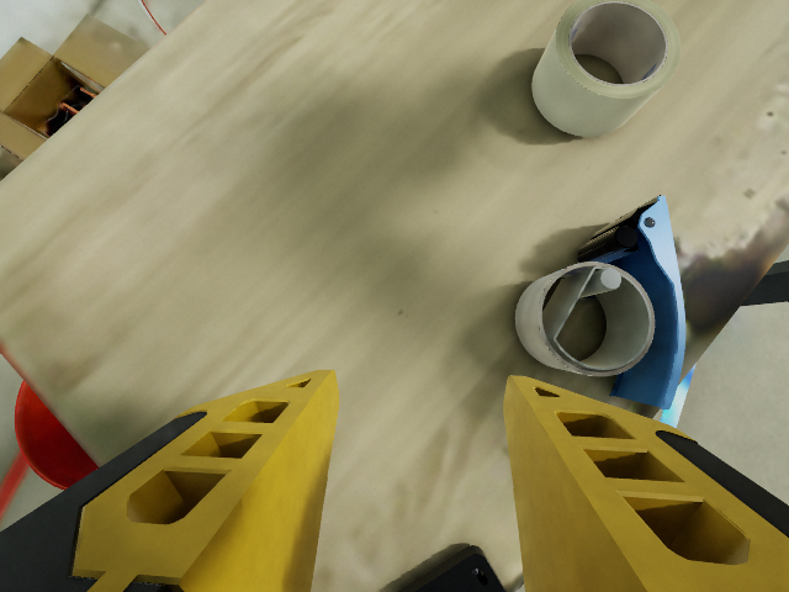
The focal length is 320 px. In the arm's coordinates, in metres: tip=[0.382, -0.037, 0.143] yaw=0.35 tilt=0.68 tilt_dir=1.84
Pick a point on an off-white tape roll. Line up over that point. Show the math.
Off-white tape roll: at (651, 35)
Going straight down, the gripper lands at: (406, 355)
Gap right in the image ~ 0.201 m
Gap up in the image ~ 0.277 m
Image right, in the arm's axes = (cos(yaw), sin(yaw)) = (cos(0.35), sin(0.35)) = (0.939, 0.343)
Image up, in the arm's axes = (-sin(yaw), cos(yaw)) = (-0.343, 0.939)
Move = gap right * image right + gap up * image up = 0.201 * (0.939, 0.343) + 0.277 * (-0.343, 0.939) = (0.094, 0.329) m
Target = tip + move = (0.382, -0.037) + (0.094, 0.329) = (0.476, 0.292) m
Length of the move = sqrt(0.094**2 + 0.329**2) = 0.342 m
Lined up to begin with (within 0.02 m)? 0.342 >= 0.02, so no
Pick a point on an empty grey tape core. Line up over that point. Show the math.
Empty grey tape core: at (531, 324)
Going straight down, the gripper lands at: (406, 355)
Gap right in the image ~ 0.094 m
Gap up in the image ~ 0.027 m
Image right, in the arm's axes = (cos(yaw), sin(yaw)) = (cos(0.35), sin(0.35)) = (0.939, 0.343)
Image up, in the arm's axes = (-sin(yaw), cos(yaw)) = (-0.343, 0.939)
Move = gap right * image right + gap up * image up = 0.094 * (0.939, 0.343) + 0.027 * (-0.343, 0.939) = (0.079, 0.058) m
Target = tip + move = (0.382, -0.037) + (0.079, 0.058) = (0.461, 0.021) m
Length of the move = sqrt(0.079**2 + 0.058**2) = 0.098 m
Lined up to begin with (within 0.02 m)? 0.098 >= 0.02, so no
